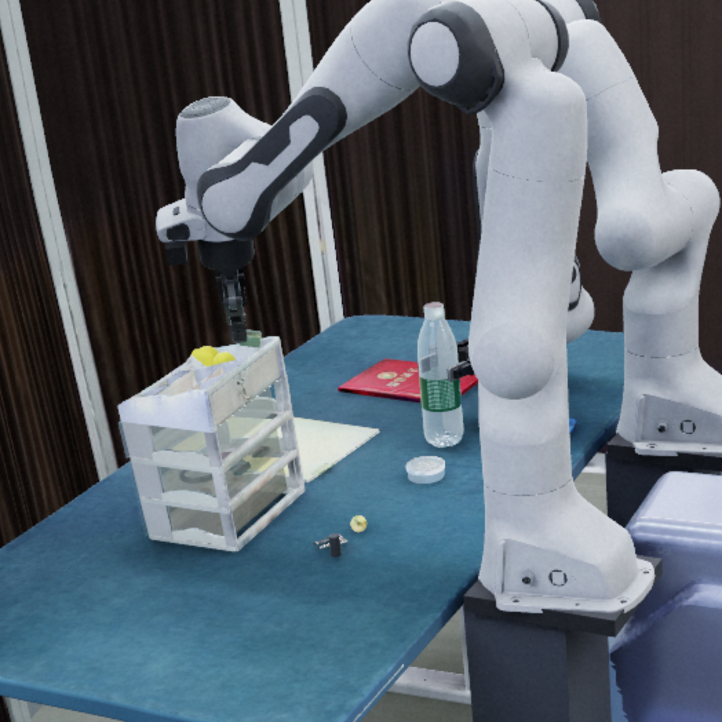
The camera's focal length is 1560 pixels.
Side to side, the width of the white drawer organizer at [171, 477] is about 26 cm.
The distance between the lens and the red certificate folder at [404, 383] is 269 cm.
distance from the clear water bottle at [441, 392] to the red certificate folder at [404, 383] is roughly 31 cm
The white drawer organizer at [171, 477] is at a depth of 217 cm.
